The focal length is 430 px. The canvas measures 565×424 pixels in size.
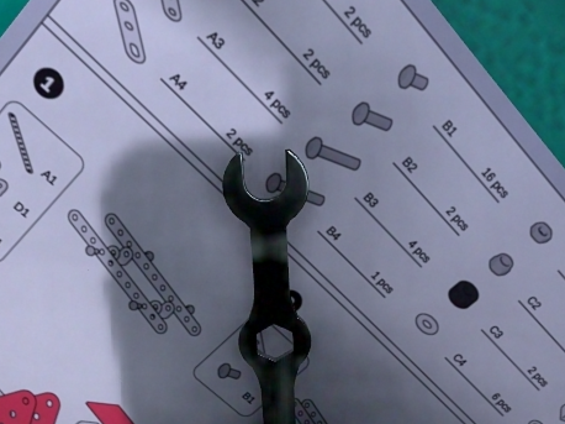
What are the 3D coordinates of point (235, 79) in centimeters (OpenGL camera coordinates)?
(-0.8, 2.1, -6.8)

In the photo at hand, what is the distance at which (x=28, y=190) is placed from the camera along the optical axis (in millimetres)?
73

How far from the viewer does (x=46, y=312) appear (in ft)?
0.261

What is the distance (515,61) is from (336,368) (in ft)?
0.205

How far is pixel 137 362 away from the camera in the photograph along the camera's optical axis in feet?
0.270

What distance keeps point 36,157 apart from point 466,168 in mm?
72

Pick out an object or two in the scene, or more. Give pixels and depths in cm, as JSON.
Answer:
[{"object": "small wrench", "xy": [274, 256], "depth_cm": 7.6}]

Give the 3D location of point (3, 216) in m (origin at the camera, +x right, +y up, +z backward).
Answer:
(-0.048, -0.001, -0.074)

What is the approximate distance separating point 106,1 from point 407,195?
0.057m

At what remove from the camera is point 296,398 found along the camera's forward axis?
8.6cm

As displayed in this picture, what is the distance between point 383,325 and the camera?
8.2cm

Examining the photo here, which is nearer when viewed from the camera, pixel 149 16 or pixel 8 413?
pixel 149 16

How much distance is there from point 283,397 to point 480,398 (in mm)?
39

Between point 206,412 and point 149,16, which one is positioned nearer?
point 149,16

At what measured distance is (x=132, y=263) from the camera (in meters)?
0.077

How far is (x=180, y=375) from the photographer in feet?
0.273

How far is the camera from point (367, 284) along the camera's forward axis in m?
0.080
